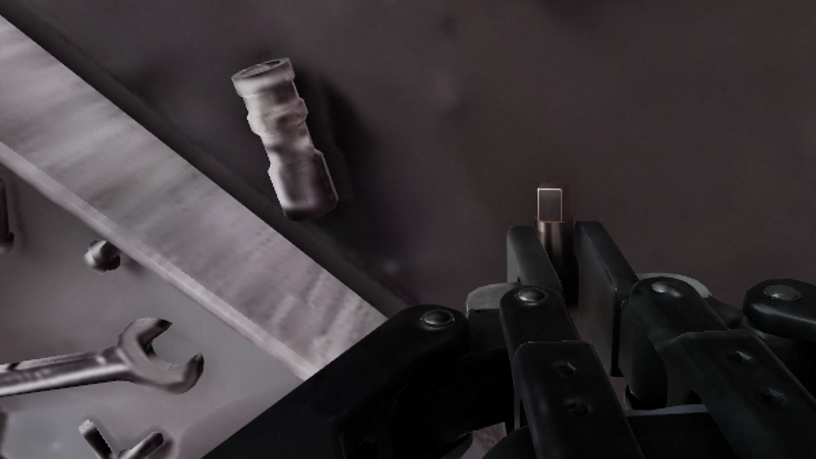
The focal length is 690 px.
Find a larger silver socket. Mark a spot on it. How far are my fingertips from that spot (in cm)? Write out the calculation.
Where the fingertips would meet: pixel (553, 259), depth ≈ 17.2 cm
Larger silver socket: pixel (292, 168), depth ≈ 19.9 cm
Forward = object depth - fingertip depth = 19.9 - 17.2 = 2.7 cm
Right of the fingertips ≈ -6.9 cm
Down from the fingertips ≈ -2.5 cm
Total distance = √(forward² + right² + down²) = √(2.7² + (-6.9)² + (-2.5)²) = 7.8 cm
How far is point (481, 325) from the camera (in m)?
0.129
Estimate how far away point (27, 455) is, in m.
0.301
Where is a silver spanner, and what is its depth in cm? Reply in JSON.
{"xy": [176, 379], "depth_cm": 25.8}
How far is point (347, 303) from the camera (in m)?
0.224
